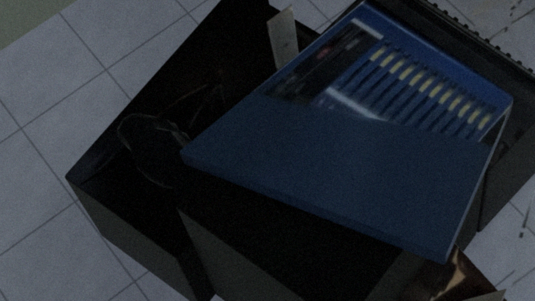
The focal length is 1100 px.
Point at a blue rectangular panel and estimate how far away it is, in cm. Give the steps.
Position in the image: (333, 137)
Opposite edges: (269, 76), (486, 170)
Apparent size = sqrt((486 - 269)**2 + (170 - 76)**2) = 236 px
Physical size ~ 49.2 cm
Distance from the camera = focal length * physical size / apparent size = 1100 * 49.2 / 236 = 229.3 cm
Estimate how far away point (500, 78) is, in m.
2.544
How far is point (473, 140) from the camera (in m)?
2.224
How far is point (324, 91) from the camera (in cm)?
232.4
